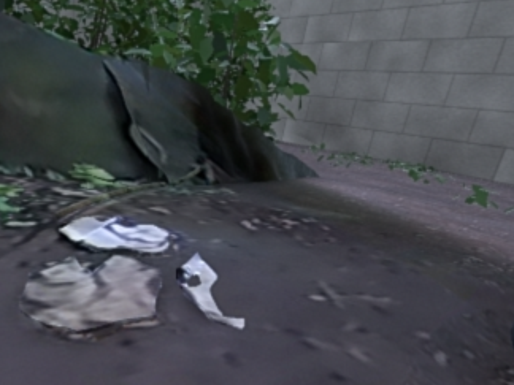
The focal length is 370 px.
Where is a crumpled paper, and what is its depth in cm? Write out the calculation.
Pixel: (73, 303)
Edges: (22, 294), (158, 294)
Size in the image = 158 - 22 = 136 px
True size: about 6.9 cm
Depth = focal length * true size / size in the image = 370 * 6.9 / 136 = 18.8 cm
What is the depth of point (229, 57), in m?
1.07
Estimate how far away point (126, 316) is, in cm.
18.5
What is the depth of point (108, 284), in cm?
20.6
